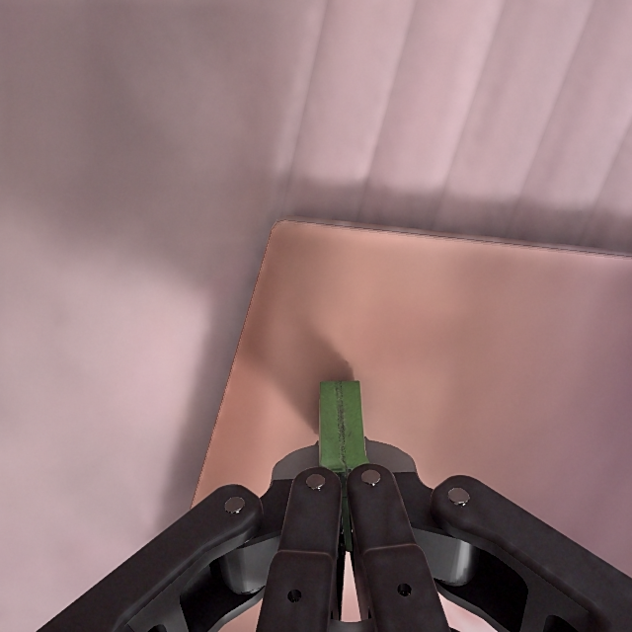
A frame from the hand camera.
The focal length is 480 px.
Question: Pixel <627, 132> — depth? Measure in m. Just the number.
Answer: 0.139

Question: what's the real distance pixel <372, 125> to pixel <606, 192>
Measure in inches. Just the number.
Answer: 2.9

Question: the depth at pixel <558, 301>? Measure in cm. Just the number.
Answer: 14.4

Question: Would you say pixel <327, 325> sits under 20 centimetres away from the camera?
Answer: Yes.

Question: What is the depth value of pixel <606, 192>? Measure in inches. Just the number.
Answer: 5.7

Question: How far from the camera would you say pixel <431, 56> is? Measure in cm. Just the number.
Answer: 13.2

